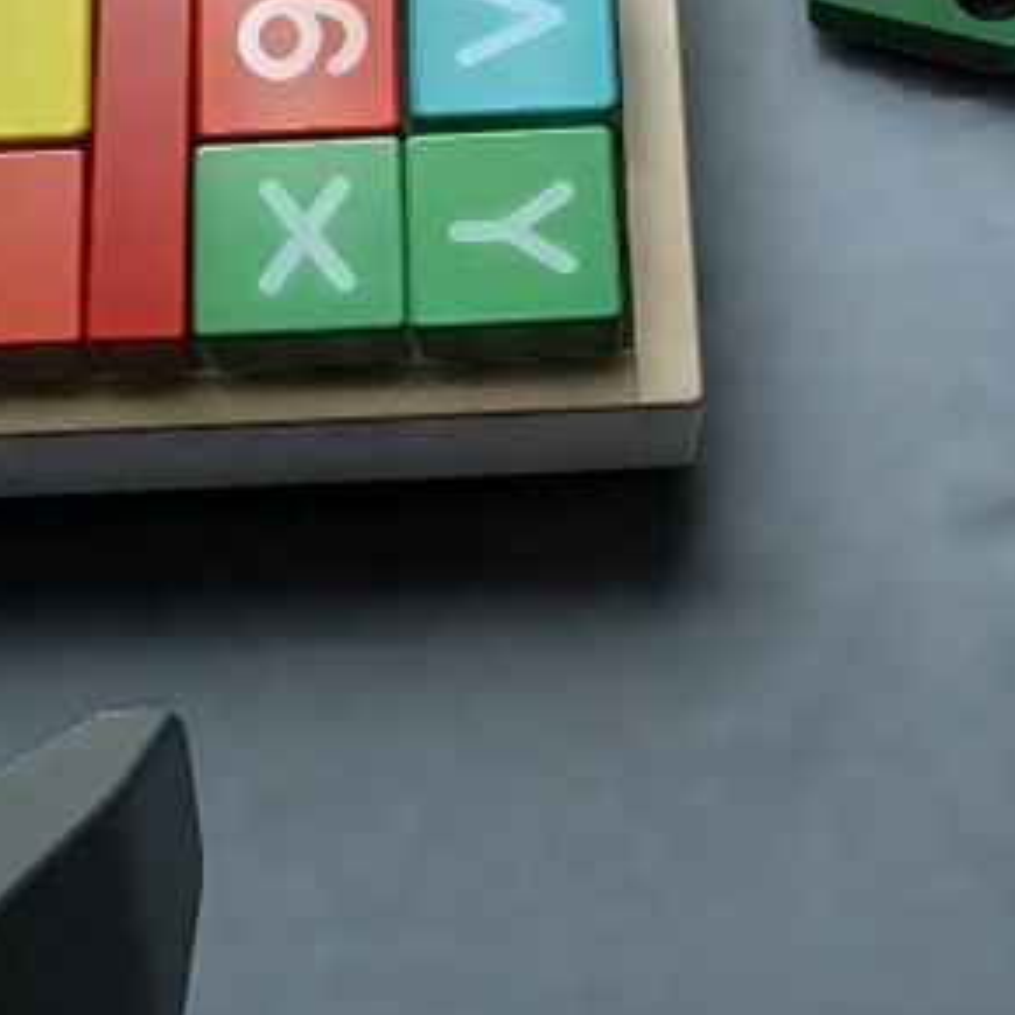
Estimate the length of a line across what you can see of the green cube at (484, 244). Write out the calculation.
Physical size: about 2.9 cm
Opposite edges: (406, 248), (619, 238)
Size in pixels = sqrt((619 - 406)^2 + (248 - 238)^2) = 213 px
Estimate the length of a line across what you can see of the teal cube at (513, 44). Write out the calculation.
Physical size: about 2.9 cm
Opposite edges: (410, 48), (615, 42)
Size in pixels = sqrt((615 - 410)^2 + (48 - 42)^2) = 205 px
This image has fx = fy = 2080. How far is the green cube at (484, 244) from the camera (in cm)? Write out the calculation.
Distance from the camera = focal length * physical size / size in pixels = 2080 * 2.9 / 213 = 28.3 cm
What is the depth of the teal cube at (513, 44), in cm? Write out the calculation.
Distance from the camera = focal length * physical size / size in pixels = 2080 * 2.9 / 205 = 29.4 cm
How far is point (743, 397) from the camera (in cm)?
31.7
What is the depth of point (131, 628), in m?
0.311
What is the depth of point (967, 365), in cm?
31.8
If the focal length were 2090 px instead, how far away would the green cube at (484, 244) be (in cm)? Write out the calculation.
Distance from the camera = focal length * physical size / size in pixels = 2090 * 2.9 / 213 = 28.5 cm
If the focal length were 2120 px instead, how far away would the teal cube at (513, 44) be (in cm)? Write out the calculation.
Distance from the camera = focal length * physical size / size in pixels = 2120 * 2.9 / 205 = 30.0 cm
